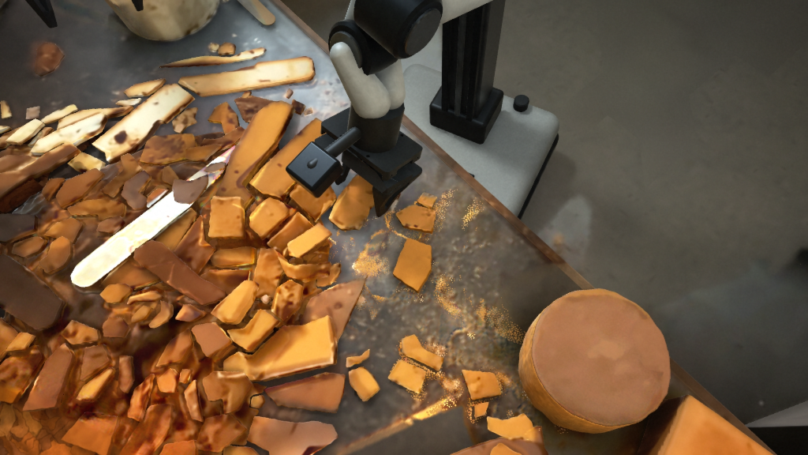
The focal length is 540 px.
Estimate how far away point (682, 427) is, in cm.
47.9
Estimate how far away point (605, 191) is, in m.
1.566
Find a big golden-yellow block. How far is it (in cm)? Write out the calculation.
Location: (311, 340)
Opposite edges: (223, 366), (336, 339)
Apparent size = √((336 − 223)² + (366 − 339)²) = 116 px
Real size ≈ 12.7 cm
Depth = focal length × real size / apparent size = 540 × 12.7 / 116 = 59.1 cm
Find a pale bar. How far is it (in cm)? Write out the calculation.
Location: (298, 68)
Opposite edges: (183, 87), (313, 66)
Apparent size = √((313 − 183)² + (87 − 66)²) = 132 px
Real size ≈ 18.8 cm
Depth = focal length × real size / apparent size = 540 × 18.8 / 132 = 76.9 cm
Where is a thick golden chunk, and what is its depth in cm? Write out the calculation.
Location: (238, 298)
Opposite edges: (220, 321), (258, 283)
Apparent size = √((258 − 220)² + (321 − 283)²) = 54 px
Real size ≈ 5.6 cm
Depth = focal length × real size / apparent size = 540 × 5.6 / 54 = 56.0 cm
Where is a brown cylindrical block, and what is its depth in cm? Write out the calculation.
Location: (604, 362)
Opposite edges: (522, 384), (664, 337)
Apparent size = √((664 − 522)² + (384 − 337)²) = 150 px
Real size ≈ 14.3 cm
Depth = focal length × real size / apparent size = 540 × 14.3 / 150 = 51.5 cm
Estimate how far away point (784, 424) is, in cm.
115.6
